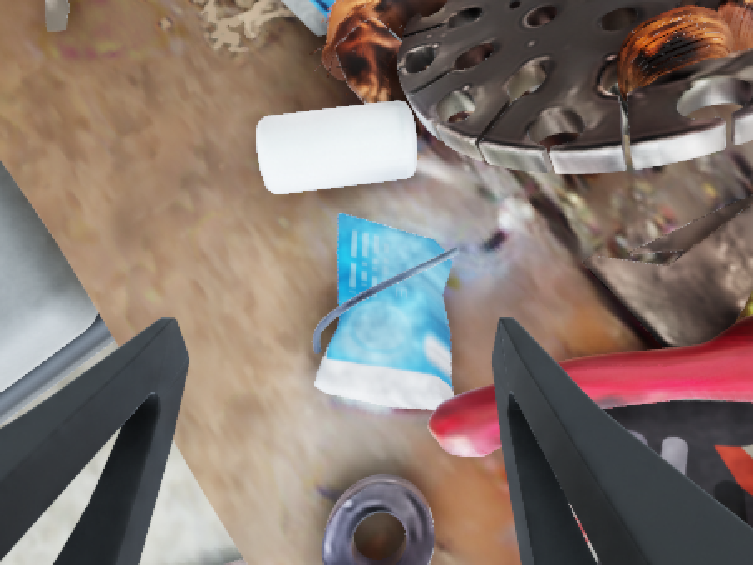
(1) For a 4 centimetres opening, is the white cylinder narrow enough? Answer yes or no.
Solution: Yes
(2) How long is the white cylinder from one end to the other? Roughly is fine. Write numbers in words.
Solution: Five centimetres
